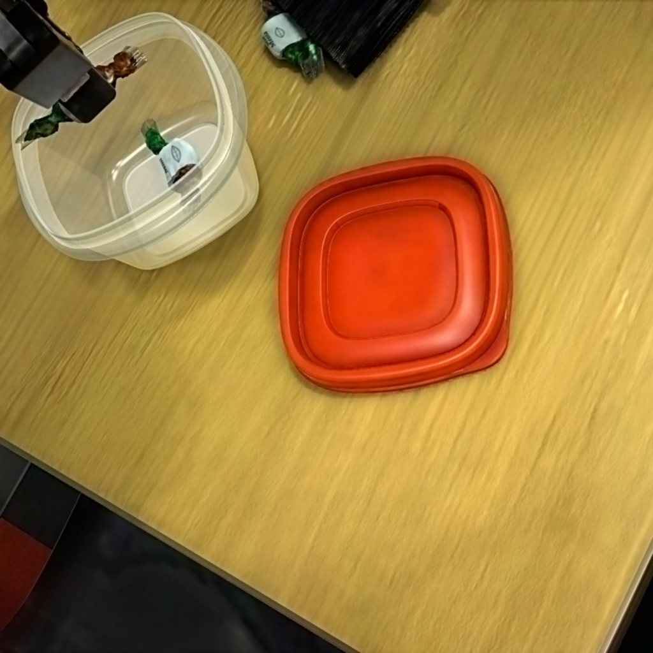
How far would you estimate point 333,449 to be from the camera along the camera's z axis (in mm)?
526

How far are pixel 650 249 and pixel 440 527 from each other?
0.502ft

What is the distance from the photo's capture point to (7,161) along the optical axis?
0.671 m

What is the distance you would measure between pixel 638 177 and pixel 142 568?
0.500 m

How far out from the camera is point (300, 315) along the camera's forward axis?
1.808 ft

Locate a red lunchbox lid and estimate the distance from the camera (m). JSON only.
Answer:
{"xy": [370, 311], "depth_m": 0.536}

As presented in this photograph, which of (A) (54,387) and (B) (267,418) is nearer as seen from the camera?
(B) (267,418)

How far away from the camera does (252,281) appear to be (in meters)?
0.576

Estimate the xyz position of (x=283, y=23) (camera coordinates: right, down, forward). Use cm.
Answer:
(-2.3, -16.2, 61.0)

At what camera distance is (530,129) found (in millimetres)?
546

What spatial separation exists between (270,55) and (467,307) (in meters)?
0.201

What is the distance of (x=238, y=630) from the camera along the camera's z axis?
32.13 inches

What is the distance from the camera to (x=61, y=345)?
1.993 ft

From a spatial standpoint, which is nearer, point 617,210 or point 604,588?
point 604,588

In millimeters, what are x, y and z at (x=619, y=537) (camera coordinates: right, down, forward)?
(119, 86, 464)

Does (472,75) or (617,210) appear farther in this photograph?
(472,75)

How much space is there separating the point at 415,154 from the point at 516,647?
24.1 centimetres

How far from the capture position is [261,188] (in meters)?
0.594
